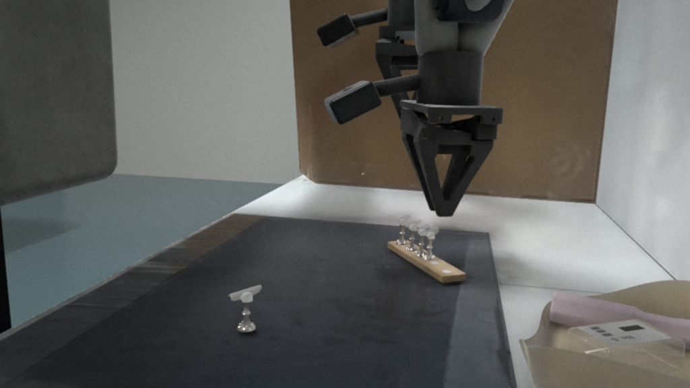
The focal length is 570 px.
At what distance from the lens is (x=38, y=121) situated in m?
0.46

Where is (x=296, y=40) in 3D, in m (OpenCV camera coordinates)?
(-0.080, -0.255, 0.949)

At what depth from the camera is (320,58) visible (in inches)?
37.21

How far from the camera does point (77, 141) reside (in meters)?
0.51

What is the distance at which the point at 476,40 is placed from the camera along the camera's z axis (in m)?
0.48

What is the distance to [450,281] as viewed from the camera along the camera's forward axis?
0.50 meters

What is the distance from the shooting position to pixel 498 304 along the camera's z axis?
45.8 cm

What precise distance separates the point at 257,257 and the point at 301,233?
103 mm

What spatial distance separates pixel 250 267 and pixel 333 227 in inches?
6.86

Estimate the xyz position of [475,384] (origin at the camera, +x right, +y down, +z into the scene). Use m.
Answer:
(0.076, 0.112, 0.335)

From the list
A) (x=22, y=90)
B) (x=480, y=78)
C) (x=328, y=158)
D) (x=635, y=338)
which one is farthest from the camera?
(x=328, y=158)

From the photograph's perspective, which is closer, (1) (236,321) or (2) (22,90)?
(1) (236,321)

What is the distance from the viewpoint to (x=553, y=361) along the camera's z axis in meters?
0.30

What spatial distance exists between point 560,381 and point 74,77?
44.9 cm

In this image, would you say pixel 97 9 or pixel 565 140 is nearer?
pixel 97 9

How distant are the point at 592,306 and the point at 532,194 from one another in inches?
20.22

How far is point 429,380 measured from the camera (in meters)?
0.34

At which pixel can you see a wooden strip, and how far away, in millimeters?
(434, 269), 512 millimeters
